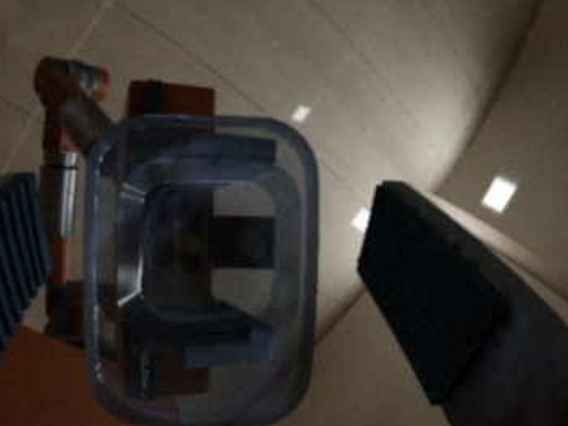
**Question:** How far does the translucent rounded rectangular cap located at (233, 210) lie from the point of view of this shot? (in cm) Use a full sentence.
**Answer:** From the lens, the translucent rounded rectangular cap located at (233, 210) is about 9.6 cm away.

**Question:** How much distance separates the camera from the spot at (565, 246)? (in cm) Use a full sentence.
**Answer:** In this image, the depth of the spot at (565, 246) is roughly 61.9 cm.

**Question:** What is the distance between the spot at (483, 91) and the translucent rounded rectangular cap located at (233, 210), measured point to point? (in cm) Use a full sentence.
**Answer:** The segment joining the spot at (483, 91) and the translucent rounded rectangular cap located at (233, 210) has a length of 51.4 cm.

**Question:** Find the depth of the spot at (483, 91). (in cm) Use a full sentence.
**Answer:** The z-distance from the camera to the spot at (483, 91) is 46.6 cm.

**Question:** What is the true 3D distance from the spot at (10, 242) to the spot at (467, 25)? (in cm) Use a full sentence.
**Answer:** The spot at (467, 25) lies at a distance from the spot at (10, 242) of about 47.9 cm.

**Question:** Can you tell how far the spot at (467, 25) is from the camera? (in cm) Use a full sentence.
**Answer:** The spot at (467, 25) sits 36.8 cm from the camera.

